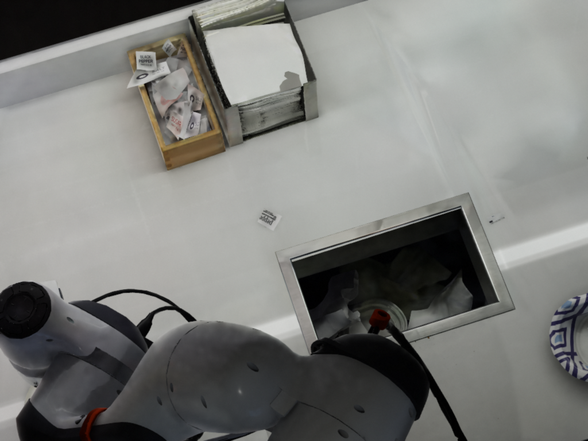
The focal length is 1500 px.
range to the salt packet near [143, 76]: 2.18 m
depth to the napkin near [271, 46]: 2.14 m
real distance the salt packet near [143, 76] to the point at [298, 119]: 0.23 m
the pink packet near [157, 97] camera distance: 2.18 m
the sugar packet near [173, 119] depth: 2.15 m
